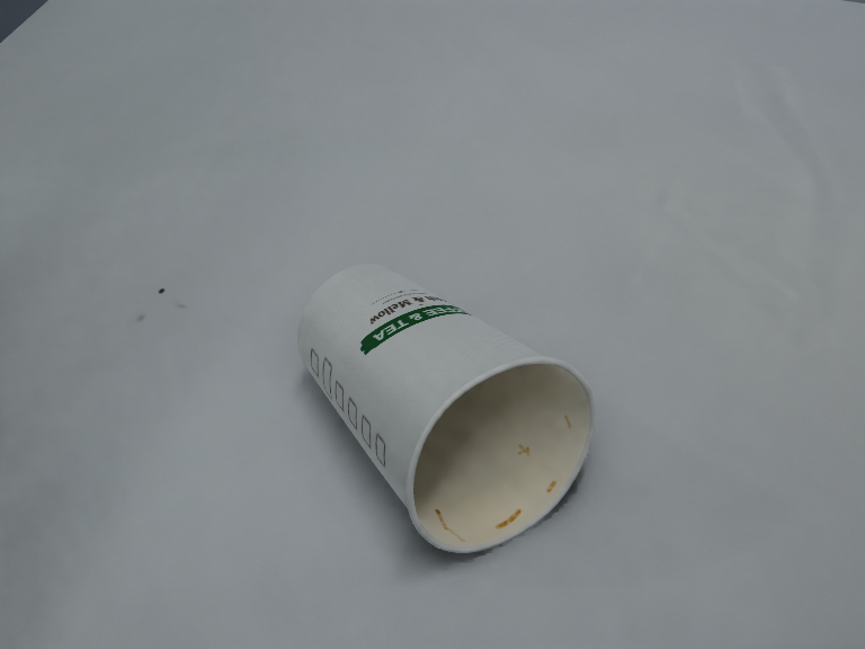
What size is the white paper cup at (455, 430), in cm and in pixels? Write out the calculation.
True size ≈ 13.1 cm
Edge pixels: (297, 346), (567, 490)
Apparent size = sqrt((567 - 297)^2 + (490 - 346)^2) = 306 px
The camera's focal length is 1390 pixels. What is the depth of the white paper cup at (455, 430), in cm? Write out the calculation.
Depth = focal length * true size / apparent size = 1390 * 13.1 / 306 = 59.5 cm
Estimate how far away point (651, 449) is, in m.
0.592
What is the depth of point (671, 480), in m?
0.578
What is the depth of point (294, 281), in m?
0.683
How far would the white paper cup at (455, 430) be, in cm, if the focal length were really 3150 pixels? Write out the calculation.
Depth = focal length * true size / apparent size = 3150 * 13.1 / 306 = 134.9 cm
